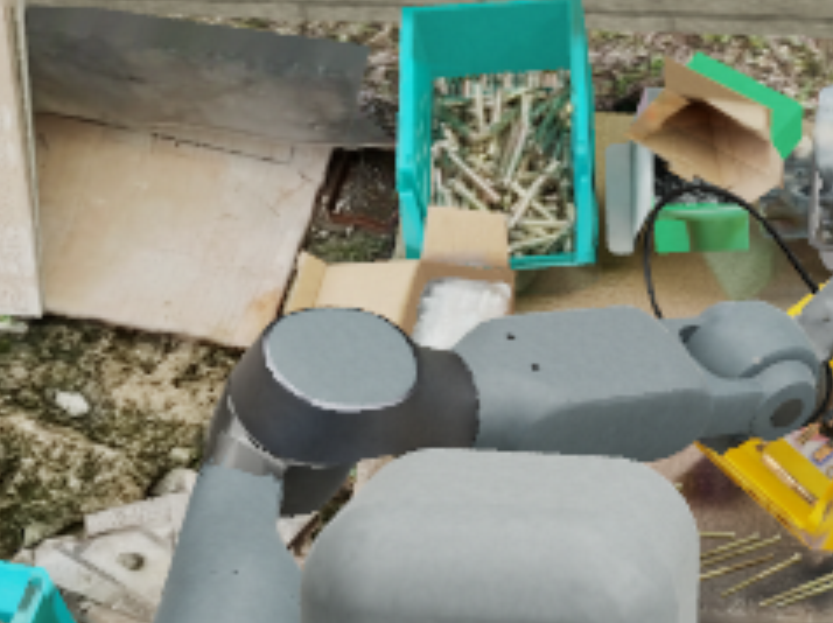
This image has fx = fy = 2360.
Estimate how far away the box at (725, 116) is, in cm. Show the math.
Physical size ≈ 9.4 cm
Edge pixels: (696, 174), (745, 77)
Size in pixels = √((745 − 696)² + (174 − 77)²) = 109 px
Distance from the camera = focal length × physical size / size in pixels = 2360 × 9.4 / 109 = 203.5 cm
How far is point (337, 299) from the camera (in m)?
1.976
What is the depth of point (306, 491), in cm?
142.1
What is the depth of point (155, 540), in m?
2.170
